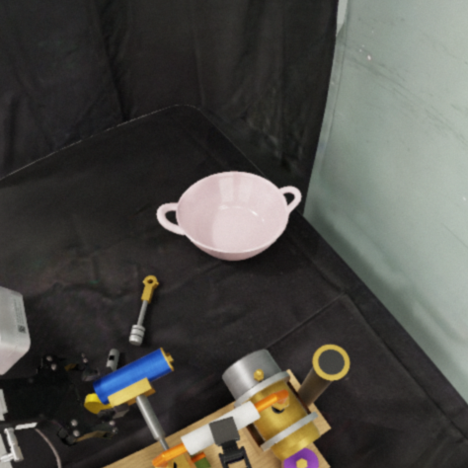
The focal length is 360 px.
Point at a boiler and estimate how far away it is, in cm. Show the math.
Position in the image: (256, 364)
Edge pixels: (227, 385), (272, 358)
Apparent span = √((272 - 227)² + (385 - 358)²) = 52 px
True span ≈ 5.4 cm
Distance = focal length · true span / apparent span = 360 · 5.4 / 52 = 37.4 cm
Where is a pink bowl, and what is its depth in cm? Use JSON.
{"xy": [244, 222], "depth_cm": 57.2}
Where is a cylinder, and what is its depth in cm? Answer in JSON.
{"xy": [114, 389], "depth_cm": 33.1}
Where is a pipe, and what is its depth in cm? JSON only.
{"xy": [205, 437], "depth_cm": 23.7}
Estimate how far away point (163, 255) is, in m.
0.563
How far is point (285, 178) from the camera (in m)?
1.049
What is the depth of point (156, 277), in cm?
53.9
